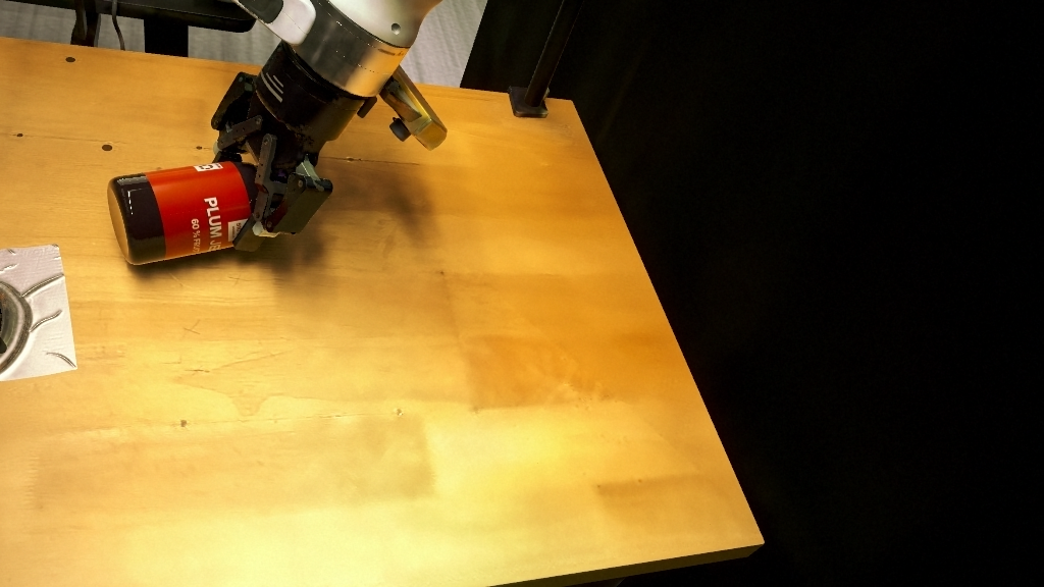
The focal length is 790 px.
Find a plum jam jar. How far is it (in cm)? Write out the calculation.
Location: (163, 228)
Edge pixels: (180, 167), (192, 254)
Span in pixels = sqrt((192 - 180)^2 + (254 - 167)^2) = 88 px
Actual span ≈ 7.1 cm
Depth = focal length * actual span / span in pixels = 790 * 7.1 / 88 = 63.7 cm
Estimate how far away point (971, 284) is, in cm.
55.3
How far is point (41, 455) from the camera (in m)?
0.531
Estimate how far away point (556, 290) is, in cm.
78.3
